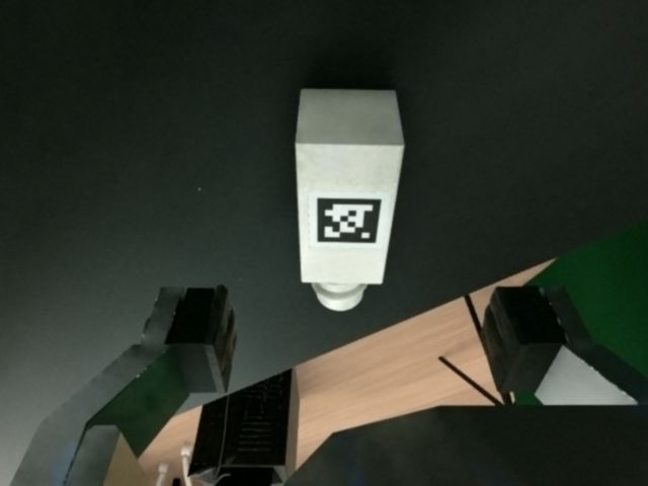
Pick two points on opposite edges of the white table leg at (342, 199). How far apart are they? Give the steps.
True size ≈ 3.0 cm
Edge pixels: (297, 199), (395, 199)
Size in the image = 395 − 297 = 98 px
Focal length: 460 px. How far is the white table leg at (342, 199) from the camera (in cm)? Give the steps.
Depth = focal length × true size / size in the image = 460 × 3.0 / 98 = 14.1 cm
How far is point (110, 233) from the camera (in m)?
0.198
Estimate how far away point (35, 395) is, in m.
0.318
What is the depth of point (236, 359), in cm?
27.6
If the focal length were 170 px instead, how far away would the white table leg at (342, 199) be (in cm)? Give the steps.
Depth = focal length × true size / size in the image = 170 × 3.0 / 98 = 5.2 cm
